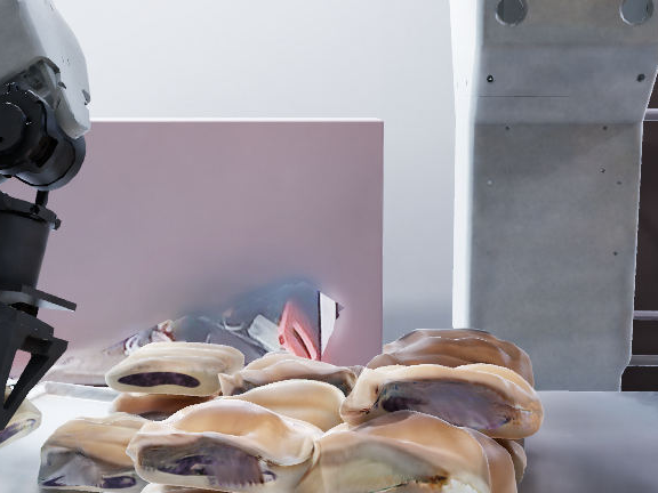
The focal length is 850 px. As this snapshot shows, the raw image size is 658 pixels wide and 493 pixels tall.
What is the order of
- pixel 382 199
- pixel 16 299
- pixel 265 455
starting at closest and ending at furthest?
pixel 265 455 → pixel 16 299 → pixel 382 199

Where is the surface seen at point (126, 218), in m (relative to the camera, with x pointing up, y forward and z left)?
(0.066, 2.018, 0.478)

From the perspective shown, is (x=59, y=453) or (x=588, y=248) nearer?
(x=59, y=453)

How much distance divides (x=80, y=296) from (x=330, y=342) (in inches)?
24.03

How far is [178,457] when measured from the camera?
1.591 feet

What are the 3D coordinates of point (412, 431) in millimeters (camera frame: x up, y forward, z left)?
(-103, 471, -47)

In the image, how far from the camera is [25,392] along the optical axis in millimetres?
634

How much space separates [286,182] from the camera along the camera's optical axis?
6.538ft

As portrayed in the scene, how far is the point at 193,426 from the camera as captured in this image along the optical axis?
504 mm

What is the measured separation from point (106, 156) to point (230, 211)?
0.313m

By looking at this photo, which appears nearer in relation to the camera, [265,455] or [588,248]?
[265,455]

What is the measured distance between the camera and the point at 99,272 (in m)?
2.040

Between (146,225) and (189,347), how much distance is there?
4.455 feet

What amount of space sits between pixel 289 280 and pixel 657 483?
57.72 inches

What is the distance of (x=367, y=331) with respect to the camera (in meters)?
2.045

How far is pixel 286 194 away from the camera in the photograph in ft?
6.553

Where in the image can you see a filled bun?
(223, 445)

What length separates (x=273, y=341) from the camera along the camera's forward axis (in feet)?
6.745
